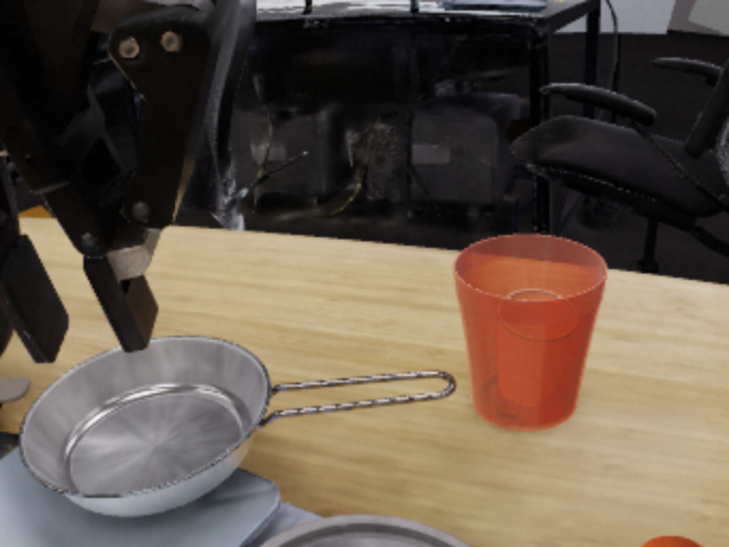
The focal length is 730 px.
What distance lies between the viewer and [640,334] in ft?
1.43

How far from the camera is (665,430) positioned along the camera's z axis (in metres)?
0.35

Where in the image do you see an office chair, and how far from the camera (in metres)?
(640, 184), 1.372 metres

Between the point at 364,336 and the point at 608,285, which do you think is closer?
the point at 364,336

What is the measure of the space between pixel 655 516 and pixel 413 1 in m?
1.65

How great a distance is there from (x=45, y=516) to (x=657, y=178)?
1.36 metres

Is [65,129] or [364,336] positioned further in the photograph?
[364,336]

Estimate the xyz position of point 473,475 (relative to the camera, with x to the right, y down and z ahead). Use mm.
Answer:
(51, 96, 336)

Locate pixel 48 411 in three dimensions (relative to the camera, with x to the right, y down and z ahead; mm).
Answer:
(-157, 63, 334)

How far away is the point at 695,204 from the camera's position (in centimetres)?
134.1

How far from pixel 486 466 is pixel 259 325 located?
20.3cm

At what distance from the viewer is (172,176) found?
0.576 ft

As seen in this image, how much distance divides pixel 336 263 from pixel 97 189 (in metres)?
0.36

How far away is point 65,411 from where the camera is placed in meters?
0.34

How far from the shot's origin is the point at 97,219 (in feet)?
0.60

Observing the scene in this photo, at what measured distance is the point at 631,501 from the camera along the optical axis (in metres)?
0.31

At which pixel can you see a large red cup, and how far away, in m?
(512, 383), 0.346 m

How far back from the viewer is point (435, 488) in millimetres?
331

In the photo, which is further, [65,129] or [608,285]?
[608,285]
